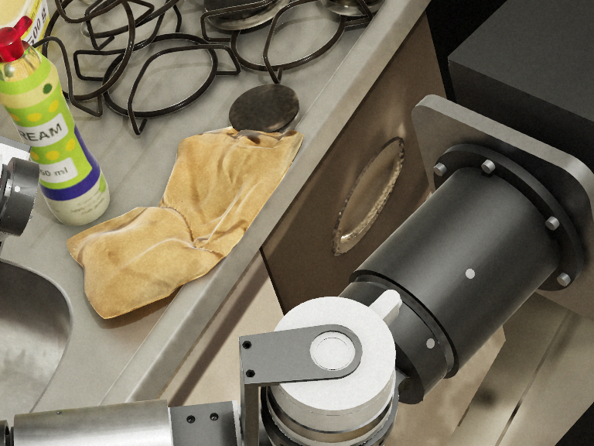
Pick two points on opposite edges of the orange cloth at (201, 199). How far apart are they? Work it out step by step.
Actual span ≈ 27.6 cm
Endpoints: (88, 298), (279, 132)
Span in pixels = sqrt((279 - 88)^2 + (298 - 132)^2) = 253 px
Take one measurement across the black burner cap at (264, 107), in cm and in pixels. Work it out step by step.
Actual span ≈ 7.8 cm
Endpoints: (231, 106), (300, 109)
Span in pixels = sqrt((300 - 231)^2 + (109 - 106)^2) = 69 px
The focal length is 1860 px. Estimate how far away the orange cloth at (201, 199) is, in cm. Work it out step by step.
Distance from the camera = focal length * actual span / span in pixels = 1860 * 27.6 / 253 = 202.9 cm
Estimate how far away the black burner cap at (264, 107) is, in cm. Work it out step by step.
Distance from the camera = focal length * actual span / span in pixels = 1860 * 7.8 / 69 = 210.3 cm
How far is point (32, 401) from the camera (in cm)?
199.0
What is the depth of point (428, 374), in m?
1.49
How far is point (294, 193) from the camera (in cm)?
194.5
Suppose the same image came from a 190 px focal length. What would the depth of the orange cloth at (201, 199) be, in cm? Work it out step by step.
Distance from the camera = focal length * actual span / span in pixels = 190 * 27.6 / 253 = 20.7 cm
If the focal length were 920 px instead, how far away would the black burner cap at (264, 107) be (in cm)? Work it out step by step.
Distance from the camera = focal length * actual span / span in pixels = 920 * 7.8 / 69 = 104.0 cm
